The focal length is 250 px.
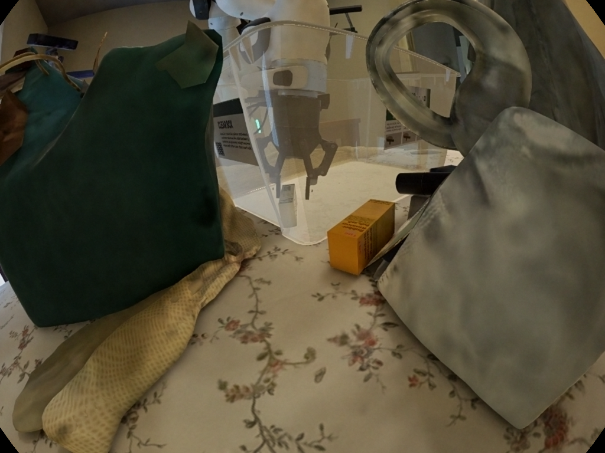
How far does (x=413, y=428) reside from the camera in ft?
0.366

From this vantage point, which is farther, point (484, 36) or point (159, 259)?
point (159, 259)

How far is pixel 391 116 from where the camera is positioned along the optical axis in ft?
1.049

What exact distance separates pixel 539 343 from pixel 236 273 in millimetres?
286

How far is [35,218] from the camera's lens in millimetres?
149

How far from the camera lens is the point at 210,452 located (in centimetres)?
10.6

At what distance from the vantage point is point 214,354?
18.4cm

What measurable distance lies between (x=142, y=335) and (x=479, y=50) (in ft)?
1.021

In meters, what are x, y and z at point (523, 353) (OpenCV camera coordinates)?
(0.113, 0.065, 0.080)

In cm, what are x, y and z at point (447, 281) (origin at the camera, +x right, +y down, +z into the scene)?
(9.0, 3.4, 13.6)

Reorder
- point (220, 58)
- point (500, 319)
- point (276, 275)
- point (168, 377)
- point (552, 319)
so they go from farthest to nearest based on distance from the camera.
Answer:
point (276, 275) > point (168, 377) > point (220, 58) > point (500, 319) > point (552, 319)

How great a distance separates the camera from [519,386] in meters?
0.081

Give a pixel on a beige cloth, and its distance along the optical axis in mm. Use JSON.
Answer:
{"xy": [152, 334], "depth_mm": 169}

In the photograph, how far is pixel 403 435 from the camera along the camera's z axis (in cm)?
10.9

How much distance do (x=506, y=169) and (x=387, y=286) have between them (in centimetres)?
15.5

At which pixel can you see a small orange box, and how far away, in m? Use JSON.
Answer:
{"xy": [349, 239], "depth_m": 0.251}

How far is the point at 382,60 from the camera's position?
0.107 meters

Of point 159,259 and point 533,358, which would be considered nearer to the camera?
point 533,358

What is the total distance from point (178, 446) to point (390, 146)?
0.417 m
